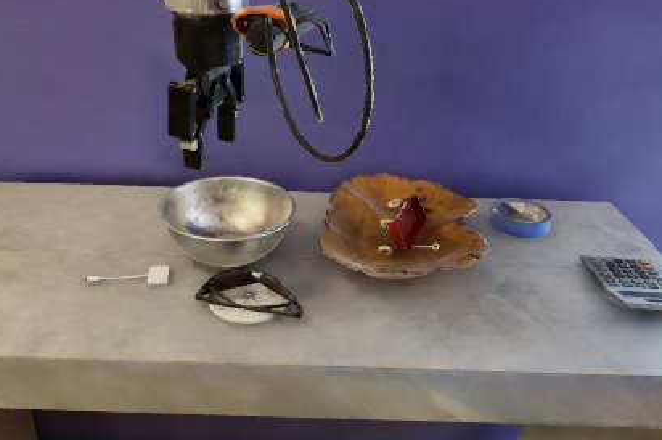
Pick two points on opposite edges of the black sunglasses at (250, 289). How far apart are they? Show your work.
True span ≈ 11.4 cm
Opposite edges: (205, 282), (293, 297)
Apparent span = √((293 - 205)² + (297 - 282)²) = 89 px
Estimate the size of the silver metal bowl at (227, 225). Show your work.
True span ≈ 17.4 cm
Opposite edges: (162, 221), (290, 221)
Apparent span = 290 - 162 = 128 px
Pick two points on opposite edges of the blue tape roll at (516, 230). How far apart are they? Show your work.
True span ≈ 9.7 cm
Opposite edges: (488, 217), (551, 217)
Apparent span = 551 - 488 = 63 px
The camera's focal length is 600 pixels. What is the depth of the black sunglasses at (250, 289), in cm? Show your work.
Depth = focal length · true span / apparent span = 600 · 11.4 / 89 = 76.9 cm
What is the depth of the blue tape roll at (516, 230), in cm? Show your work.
Depth = focal length · true span / apparent span = 600 · 9.7 / 63 = 92.4 cm
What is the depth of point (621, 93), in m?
1.03
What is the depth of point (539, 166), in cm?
108.6
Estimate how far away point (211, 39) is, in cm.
62.7
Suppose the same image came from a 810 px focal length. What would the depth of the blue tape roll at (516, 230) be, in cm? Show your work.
Depth = focal length · true span / apparent span = 810 · 9.7 / 63 = 124.7 cm
